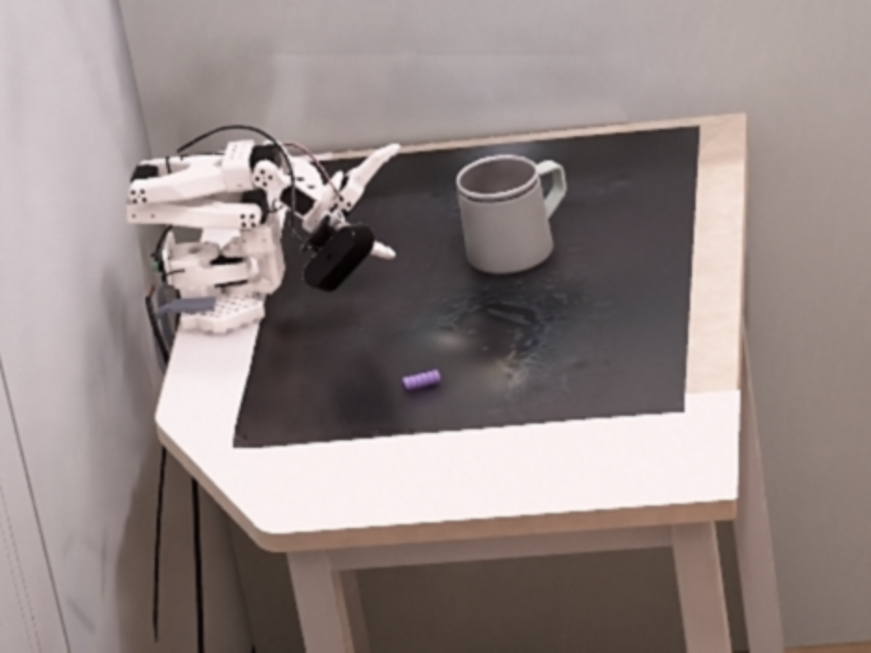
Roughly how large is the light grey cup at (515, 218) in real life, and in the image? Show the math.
Actual span ≈ 12.7 cm
Edge pixels: (507, 154), (523, 270)
Span in pixels = √((523 − 507)² + (270 − 154)²) = 117 px
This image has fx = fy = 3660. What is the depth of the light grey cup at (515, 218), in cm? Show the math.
Depth = focal length × actual span / span in pixels = 3660 × 12.7 / 117 = 397.3 cm
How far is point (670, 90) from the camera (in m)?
4.100
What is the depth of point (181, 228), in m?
4.238
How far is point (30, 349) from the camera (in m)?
3.607
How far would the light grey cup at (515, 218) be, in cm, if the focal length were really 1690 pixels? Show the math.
Depth = focal length × actual span / span in pixels = 1690 × 12.7 / 117 = 183.4 cm
